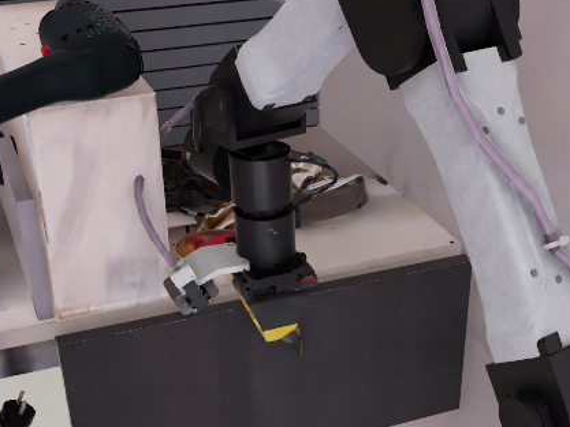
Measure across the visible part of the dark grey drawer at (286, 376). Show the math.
Real size ~ 45.0 cm
Endpoints: (70, 421), (464, 341)
Size in pixels = sqrt((464 - 70)**2 + (421 - 341)**2) = 402 px
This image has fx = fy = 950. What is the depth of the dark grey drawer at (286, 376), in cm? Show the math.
Distance from the camera = focal length * real size / size in pixels = 950 * 45.0 / 402 = 106.3 cm
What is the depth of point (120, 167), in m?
0.882
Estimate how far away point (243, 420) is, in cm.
103.4
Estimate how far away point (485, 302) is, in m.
0.623
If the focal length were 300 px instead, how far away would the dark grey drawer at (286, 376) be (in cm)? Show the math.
Distance from the camera = focal length * real size / size in pixels = 300 * 45.0 / 402 = 33.6 cm
